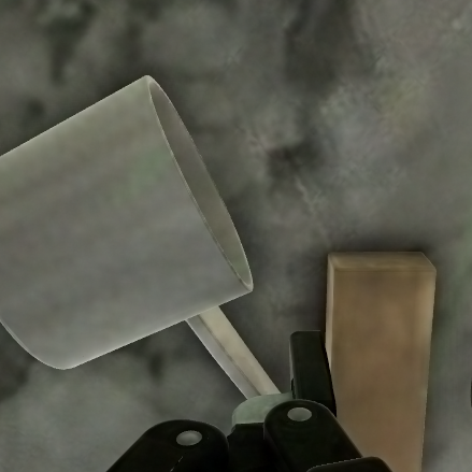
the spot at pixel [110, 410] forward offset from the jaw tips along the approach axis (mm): 25
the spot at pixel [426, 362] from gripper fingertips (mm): 15
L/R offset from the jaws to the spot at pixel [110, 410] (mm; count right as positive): -71
